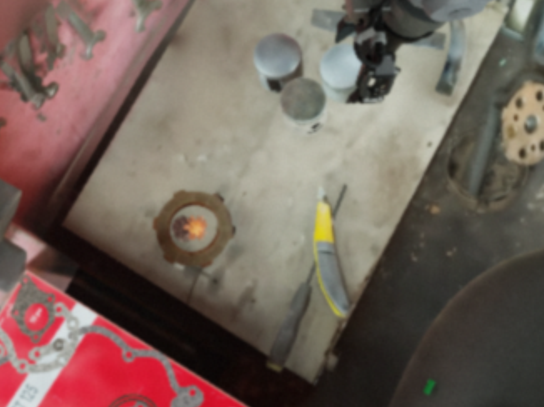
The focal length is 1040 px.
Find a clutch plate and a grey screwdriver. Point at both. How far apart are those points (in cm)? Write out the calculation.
Clutch plate: pixel (528, 134), depth ≈ 138.1 cm
Grey screwdriver: pixel (276, 361), depth ≈ 120.2 cm
Offset in the image plane ≈ 42.3 cm
Depth offset = 138.1 - 120.2 = 17.9 cm
Total distance = sqrt(offset in the image plane^2 + depth offset^2) = sqrt(42.3^2 + 17.9^2) = 45.9 cm
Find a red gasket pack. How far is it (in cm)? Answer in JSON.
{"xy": [62, 397], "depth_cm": 114.6}
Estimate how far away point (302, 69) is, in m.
1.30
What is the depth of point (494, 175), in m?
1.39
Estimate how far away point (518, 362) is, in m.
1.06
